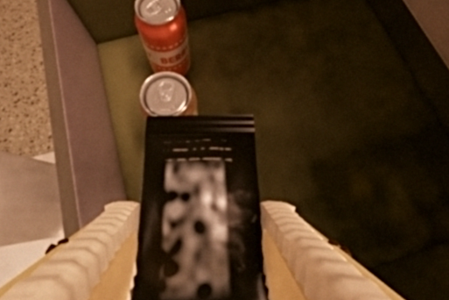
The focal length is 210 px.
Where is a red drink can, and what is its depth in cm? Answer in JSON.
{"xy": [155, 19], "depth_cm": 24.7}
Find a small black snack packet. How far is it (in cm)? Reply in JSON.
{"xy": [172, 295], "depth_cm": 9.1}
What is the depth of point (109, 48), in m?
0.373
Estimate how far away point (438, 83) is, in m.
0.321
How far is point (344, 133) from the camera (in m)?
0.329
